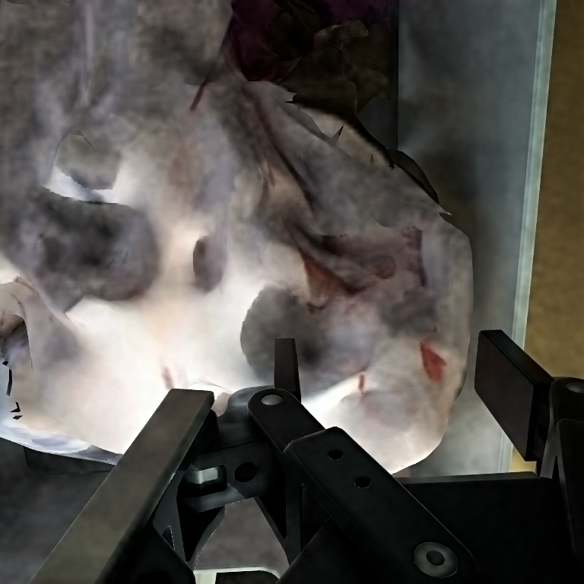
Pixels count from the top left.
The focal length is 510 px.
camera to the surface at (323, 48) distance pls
That's 0.193 m.
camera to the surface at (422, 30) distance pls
That's 0.257 m.
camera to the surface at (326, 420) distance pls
That's 0.199 m.
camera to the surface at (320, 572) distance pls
That's 0.077 m.
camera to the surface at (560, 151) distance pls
That's 0.326 m.
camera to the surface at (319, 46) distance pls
That's 0.226 m.
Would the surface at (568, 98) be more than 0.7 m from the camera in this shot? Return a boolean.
False
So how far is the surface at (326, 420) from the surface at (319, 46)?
Roughly 0.160 m in a straight line.
